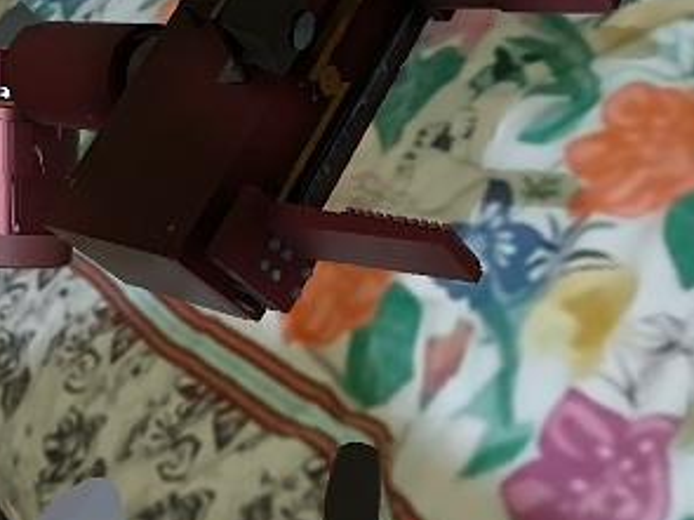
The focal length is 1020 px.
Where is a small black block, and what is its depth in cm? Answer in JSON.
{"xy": [342, 507], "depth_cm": 54.2}
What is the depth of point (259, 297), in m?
0.340
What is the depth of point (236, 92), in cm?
34.7
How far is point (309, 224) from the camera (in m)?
0.314
